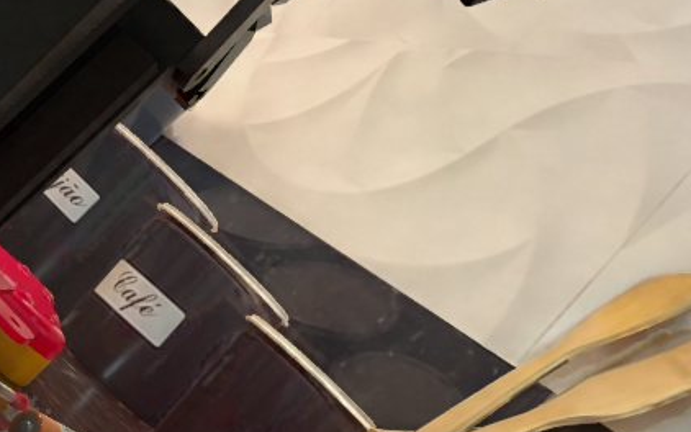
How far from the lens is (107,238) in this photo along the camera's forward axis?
0.68 m

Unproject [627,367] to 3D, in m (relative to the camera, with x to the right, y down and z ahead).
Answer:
(0.163, 0.090, 0.566)

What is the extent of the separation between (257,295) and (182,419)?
108 millimetres

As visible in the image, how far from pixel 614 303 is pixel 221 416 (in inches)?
10.08

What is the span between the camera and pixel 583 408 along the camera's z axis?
54.2 centimetres

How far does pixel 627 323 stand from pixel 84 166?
401 mm

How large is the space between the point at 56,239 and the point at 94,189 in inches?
1.93

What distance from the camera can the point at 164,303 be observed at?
601 millimetres

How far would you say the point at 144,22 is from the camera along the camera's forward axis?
0.19 m

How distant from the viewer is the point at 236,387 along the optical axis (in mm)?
545

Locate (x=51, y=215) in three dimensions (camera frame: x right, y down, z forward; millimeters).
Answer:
(-228, -1, 676)

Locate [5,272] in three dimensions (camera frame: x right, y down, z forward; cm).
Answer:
(-16.2, 2.7, 41.2)

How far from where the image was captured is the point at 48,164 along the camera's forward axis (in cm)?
17.5

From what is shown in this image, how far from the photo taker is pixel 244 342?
564 millimetres

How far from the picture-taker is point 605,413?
0.54 meters

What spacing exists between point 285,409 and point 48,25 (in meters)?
0.44

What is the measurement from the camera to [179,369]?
1.985ft
